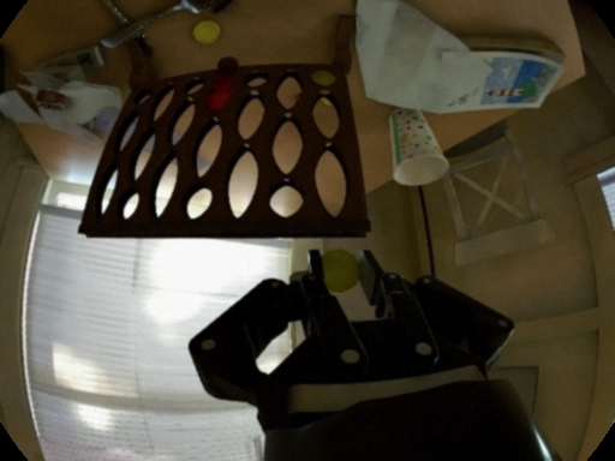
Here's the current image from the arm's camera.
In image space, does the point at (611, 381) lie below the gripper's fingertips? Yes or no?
Yes.

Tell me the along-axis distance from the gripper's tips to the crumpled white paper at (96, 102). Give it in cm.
15.3 centimeters.

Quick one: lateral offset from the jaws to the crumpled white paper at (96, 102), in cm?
33.4 centimeters left to line up with the crumpled white paper at (96, 102).

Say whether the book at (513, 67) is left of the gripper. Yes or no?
No

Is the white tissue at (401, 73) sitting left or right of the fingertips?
Right for the white tissue at (401, 73).

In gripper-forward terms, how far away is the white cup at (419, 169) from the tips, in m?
Roughly 0.232 meters ahead of the tips.

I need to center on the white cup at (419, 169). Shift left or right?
right

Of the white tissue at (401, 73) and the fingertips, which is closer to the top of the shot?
The white tissue at (401, 73) is nearer the top of the shot than the fingertips.

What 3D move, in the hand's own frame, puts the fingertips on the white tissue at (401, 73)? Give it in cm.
Using the gripper's own axes, the move from the fingertips to the white tissue at (401, 73) is 11.0 centimeters right, 18.5 centimeters up and 16.7 centimeters forward.

